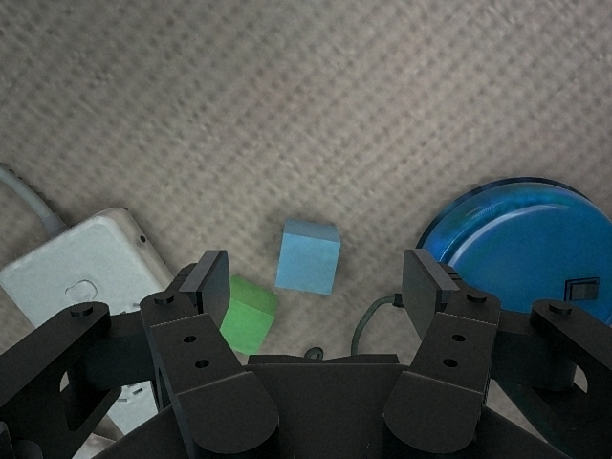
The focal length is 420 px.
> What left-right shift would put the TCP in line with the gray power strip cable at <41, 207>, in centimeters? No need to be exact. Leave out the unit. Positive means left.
17
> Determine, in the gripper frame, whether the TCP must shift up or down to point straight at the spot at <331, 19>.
up
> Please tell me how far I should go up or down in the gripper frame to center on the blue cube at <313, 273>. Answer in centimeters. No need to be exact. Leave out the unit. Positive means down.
4
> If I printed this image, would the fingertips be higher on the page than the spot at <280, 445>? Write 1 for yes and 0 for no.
1
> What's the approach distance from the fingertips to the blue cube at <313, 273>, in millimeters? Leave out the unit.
96
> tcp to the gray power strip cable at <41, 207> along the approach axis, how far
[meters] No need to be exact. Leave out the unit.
0.12
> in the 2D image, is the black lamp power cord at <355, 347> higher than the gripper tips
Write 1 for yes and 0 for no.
0
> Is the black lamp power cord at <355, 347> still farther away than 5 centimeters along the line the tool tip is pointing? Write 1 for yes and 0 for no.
1
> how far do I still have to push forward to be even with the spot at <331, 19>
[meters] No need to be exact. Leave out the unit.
0.13
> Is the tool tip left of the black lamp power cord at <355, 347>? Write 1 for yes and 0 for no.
1
